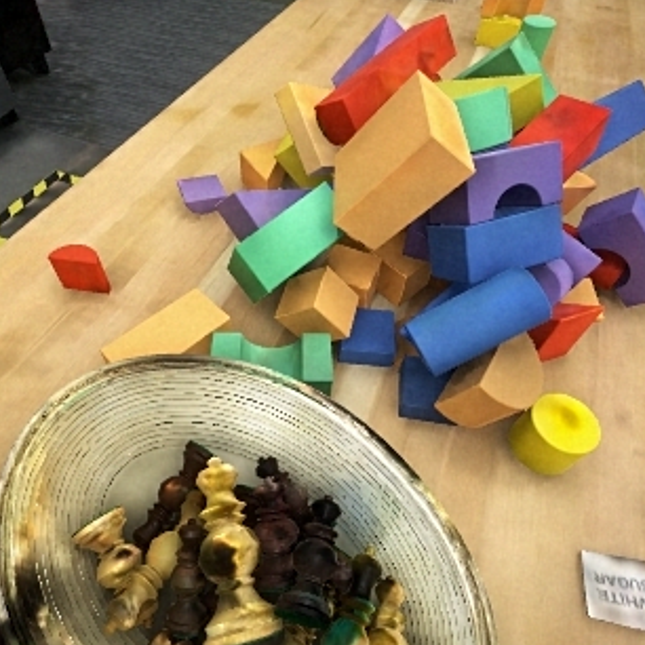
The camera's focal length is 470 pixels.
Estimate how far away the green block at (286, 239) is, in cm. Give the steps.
True size ≈ 3.5 cm
Edges: (272, 219), (305, 264)
Size in the image = √((305 − 272)² + (264 − 219)²) = 56 px
Distance from the camera = focal length × true size / size in the image = 470 × 3.5 / 56 = 29.4 cm
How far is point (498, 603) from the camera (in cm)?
24.0
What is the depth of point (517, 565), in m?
0.251
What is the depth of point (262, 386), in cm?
26.4
